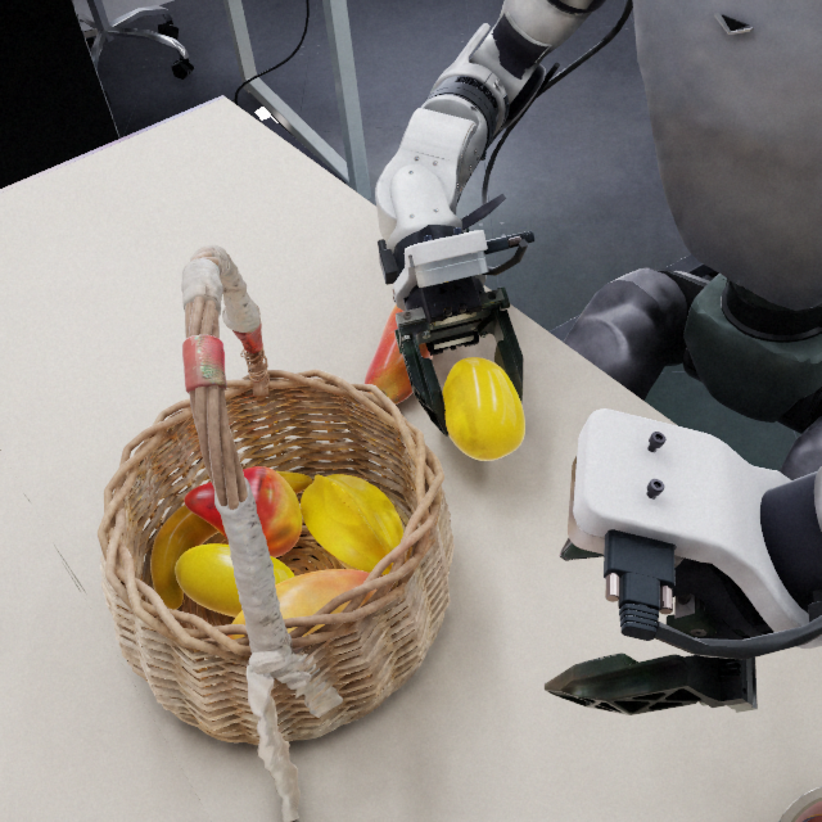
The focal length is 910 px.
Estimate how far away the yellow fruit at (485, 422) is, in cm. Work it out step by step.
Real size ≈ 7.1 cm
Edge pixels: (464, 358), (498, 458)
Size in pixels = √((498 − 464)² + (458 − 358)²) = 106 px
Depth = focal length × real size / size in pixels = 910 × 7.1 / 106 = 61.0 cm
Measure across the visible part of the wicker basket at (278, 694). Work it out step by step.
Real size ≈ 21.3 cm
Edge pixels: (129, 665), (378, 388)
Size in pixels = √((378 − 129)² + (665 − 388)²) = 372 px
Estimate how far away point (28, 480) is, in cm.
66.7
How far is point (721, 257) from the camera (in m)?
0.713
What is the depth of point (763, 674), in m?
0.522
